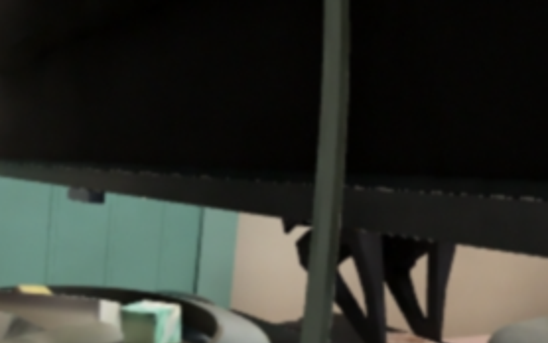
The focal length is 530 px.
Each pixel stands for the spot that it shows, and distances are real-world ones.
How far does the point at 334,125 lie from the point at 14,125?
1.061ft

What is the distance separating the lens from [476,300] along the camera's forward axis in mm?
1521

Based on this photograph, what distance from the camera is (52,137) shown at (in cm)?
29.1

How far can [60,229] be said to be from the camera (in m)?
0.852

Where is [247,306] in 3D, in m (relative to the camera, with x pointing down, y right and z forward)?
(0.288, -0.058, 1.095)

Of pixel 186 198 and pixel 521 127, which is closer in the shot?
pixel 521 127

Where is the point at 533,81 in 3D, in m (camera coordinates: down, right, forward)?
(-0.015, 0.045, 0.098)

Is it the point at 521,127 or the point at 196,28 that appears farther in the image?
the point at 196,28

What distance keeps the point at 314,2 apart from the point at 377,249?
0.639ft

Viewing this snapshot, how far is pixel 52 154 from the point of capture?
28.9 cm

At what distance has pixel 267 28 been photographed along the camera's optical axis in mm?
156

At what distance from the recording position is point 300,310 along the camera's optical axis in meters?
1.173

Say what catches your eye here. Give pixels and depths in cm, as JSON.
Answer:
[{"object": "teal small cube", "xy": [146, 320], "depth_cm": 23.0}]

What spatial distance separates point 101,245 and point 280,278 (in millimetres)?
415

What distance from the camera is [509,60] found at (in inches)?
4.01

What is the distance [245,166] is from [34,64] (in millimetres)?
226

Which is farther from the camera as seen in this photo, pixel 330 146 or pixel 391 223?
pixel 391 223

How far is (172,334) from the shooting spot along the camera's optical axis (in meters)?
0.241
